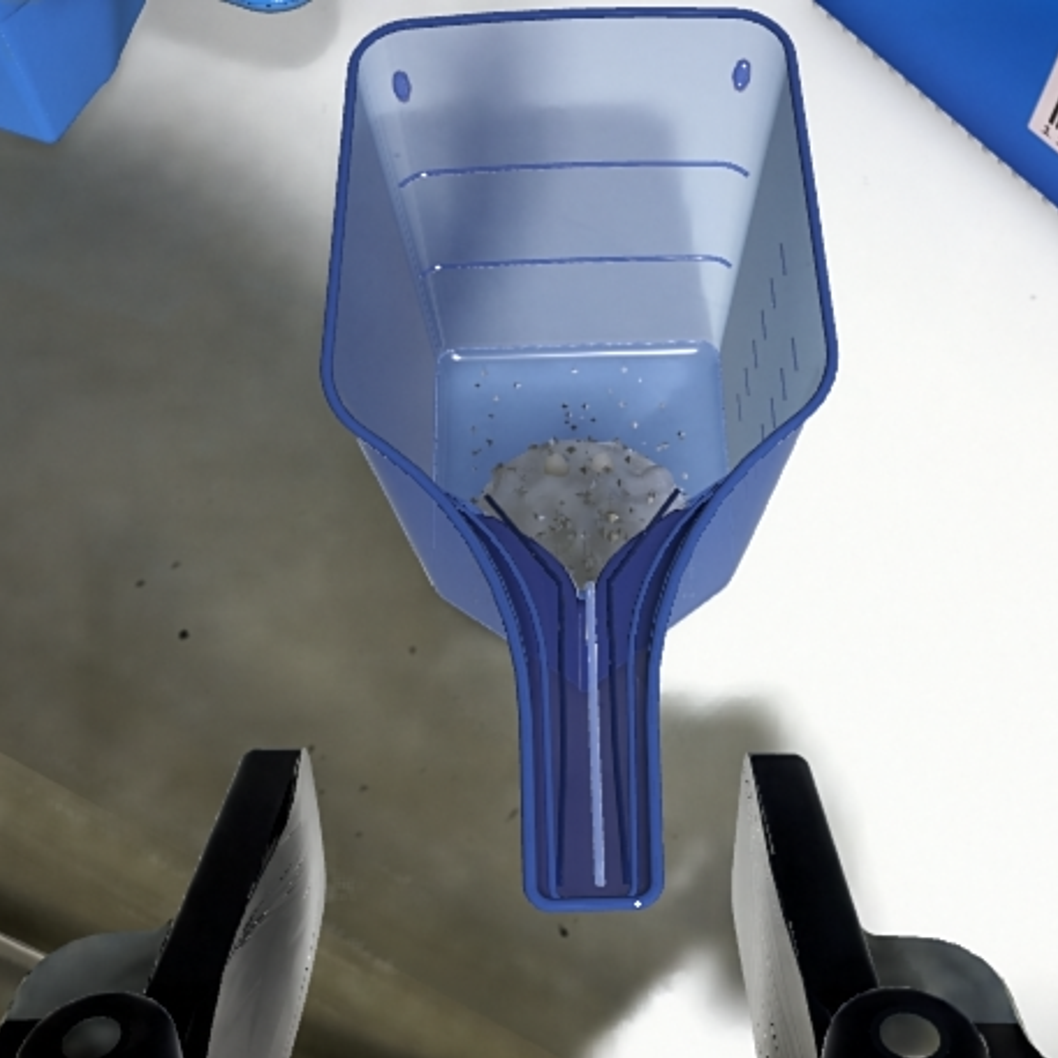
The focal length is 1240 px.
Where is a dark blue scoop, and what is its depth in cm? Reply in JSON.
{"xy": [691, 207], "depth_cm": 20.7}
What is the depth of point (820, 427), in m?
0.228
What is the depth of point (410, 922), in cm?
20.4
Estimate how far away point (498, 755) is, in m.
0.208
